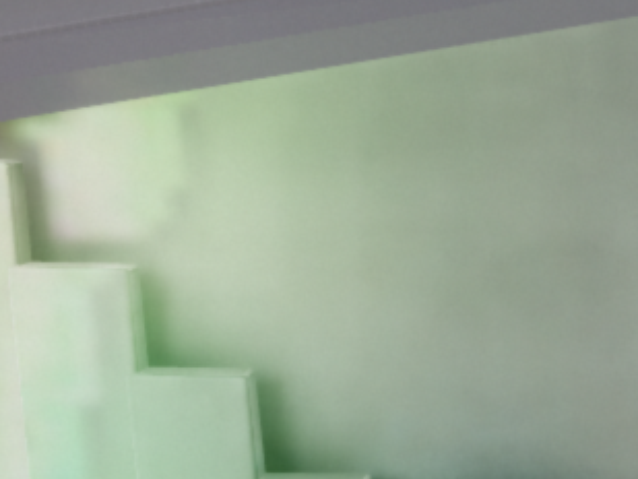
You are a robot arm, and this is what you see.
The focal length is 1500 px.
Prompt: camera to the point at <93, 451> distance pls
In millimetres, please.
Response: 120 mm.

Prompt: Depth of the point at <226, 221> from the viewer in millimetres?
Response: 121 mm.

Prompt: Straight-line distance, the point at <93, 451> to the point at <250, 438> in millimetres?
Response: 13 mm.

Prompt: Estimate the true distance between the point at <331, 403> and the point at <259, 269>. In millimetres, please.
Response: 12 mm.

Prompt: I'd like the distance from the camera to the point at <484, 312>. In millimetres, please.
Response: 119 mm.

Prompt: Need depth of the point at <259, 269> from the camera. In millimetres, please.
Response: 121 mm.

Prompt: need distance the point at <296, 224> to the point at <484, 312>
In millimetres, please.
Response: 17 mm.

